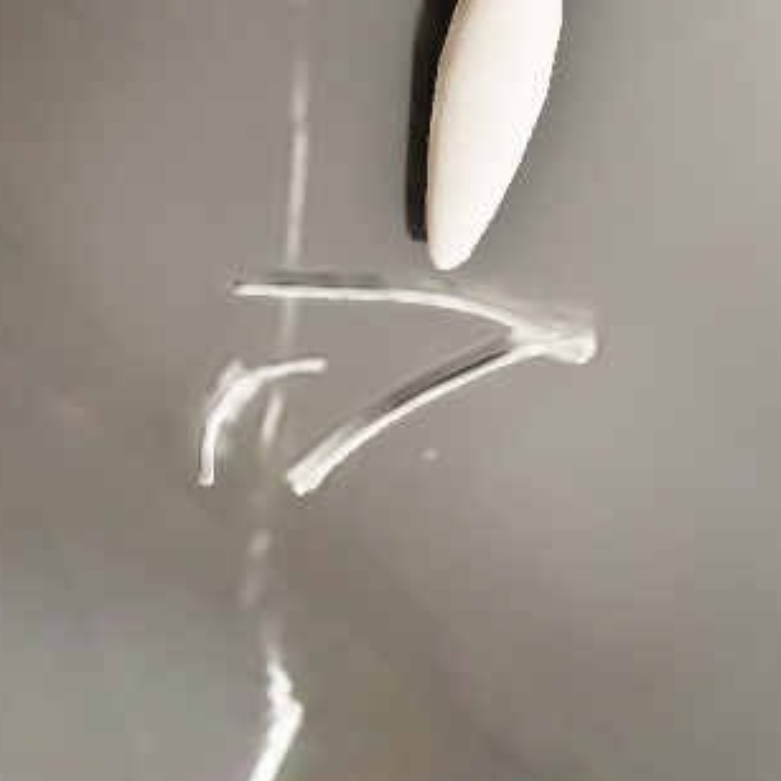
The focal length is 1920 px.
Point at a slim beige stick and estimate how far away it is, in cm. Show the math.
Location: (476, 151)
Edge pixels: (452, 19), (554, 58)
Span in the image = √((554 - 452)² + (58 - 19)²) = 109 px
Actual span ≈ 1.0 cm
Depth = focal length · actual span / span in the image = 1920 · 1.0 / 109 = 17.6 cm
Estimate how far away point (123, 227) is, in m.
0.204
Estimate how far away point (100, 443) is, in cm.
22.1
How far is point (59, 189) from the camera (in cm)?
20.2
